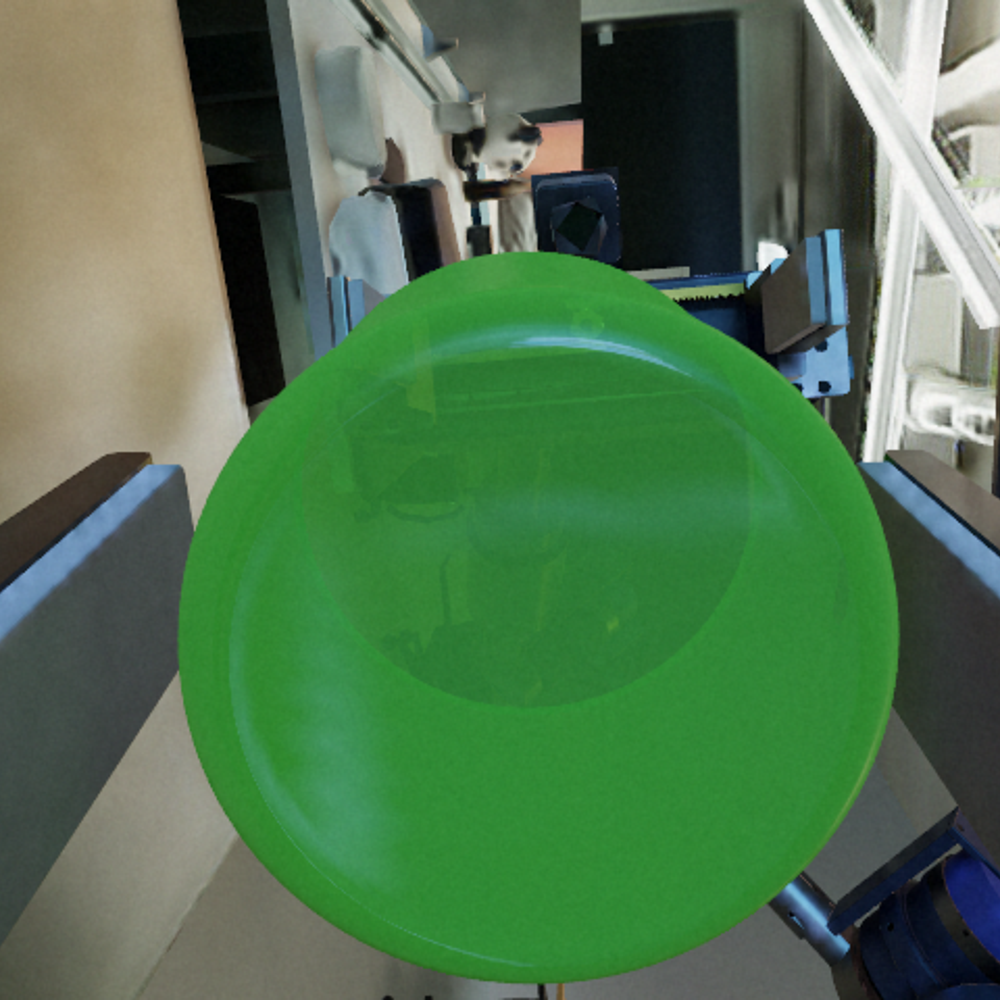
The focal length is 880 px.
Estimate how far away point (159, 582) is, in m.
0.077
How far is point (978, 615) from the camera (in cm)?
6.2
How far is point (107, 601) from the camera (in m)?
0.067
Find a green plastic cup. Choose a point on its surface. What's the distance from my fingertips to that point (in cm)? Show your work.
Where the fingertips would meet: at (524, 543), depth ≈ 8.7 cm
Green plastic cup: at (603, 728), depth ≈ 6.8 cm
Ahead = object depth − fingertip depth = 6.8 − 8.7 = -1.9 cm
Right of the fingertips ≈ 0.7 cm
Down from the fingertips ≈ 1.3 cm
Total distance = √(ahead² + right² + down²) = √((-1.9)² + 0.7² + 1.3²) = 2.4 cm
